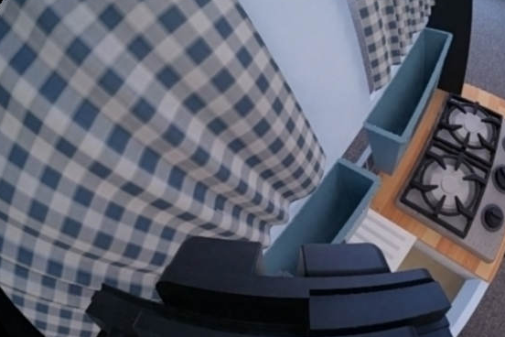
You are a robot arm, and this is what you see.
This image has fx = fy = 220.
1. How far does the arm still need to advance before the fingertips are even with the knob @ <493, 218> in cm?
8.8 cm
2. In gripper coordinates, how is point <315, 168> offset from the fingertips in cm?
2.4 cm right, 6.1 cm up, 5.6 cm forward
3. In the photo, does the knob @ <493, 218> appear to the left of the hand?
no
